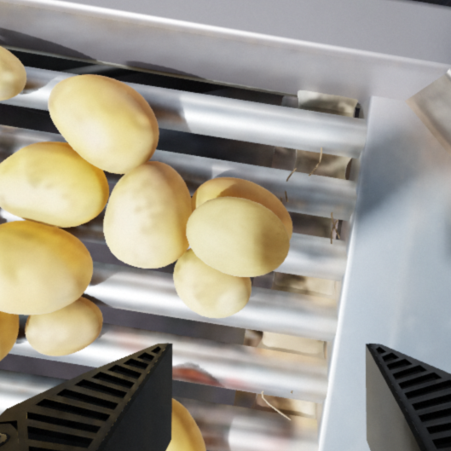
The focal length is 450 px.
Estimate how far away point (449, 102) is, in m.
0.187
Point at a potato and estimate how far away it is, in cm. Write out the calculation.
Position in the image: (149, 218)
Edge pixels: (143, 268), (152, 161)
Size in pixels = √((152 - 143)² + (268 - 161)²) = 107 px
Real size ≈ 4.7 cm
Distance from the camera = focal length · real size / size in pixels = 450 · 4.7 / 107 = 19.8 cm
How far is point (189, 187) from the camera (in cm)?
22.4
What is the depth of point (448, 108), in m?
0.192
